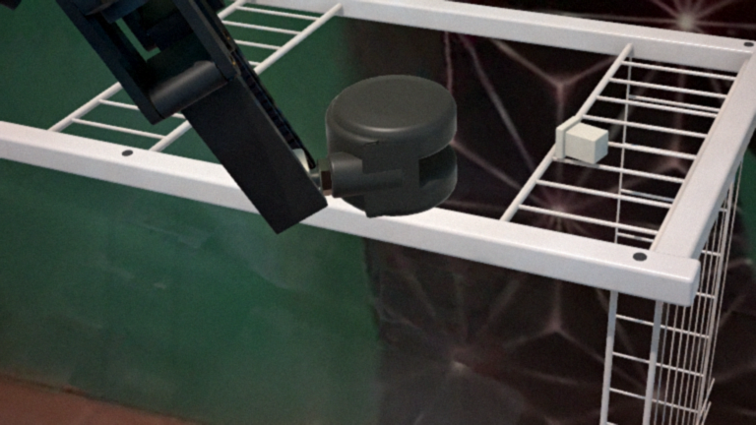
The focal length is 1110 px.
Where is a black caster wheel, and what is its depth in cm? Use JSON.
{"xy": [389, 178], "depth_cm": 42.7}
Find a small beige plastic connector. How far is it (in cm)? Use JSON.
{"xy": [572, 135], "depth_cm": 60.4}
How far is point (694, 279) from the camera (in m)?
0.503
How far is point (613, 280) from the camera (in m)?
0.520
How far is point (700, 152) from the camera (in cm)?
61.3
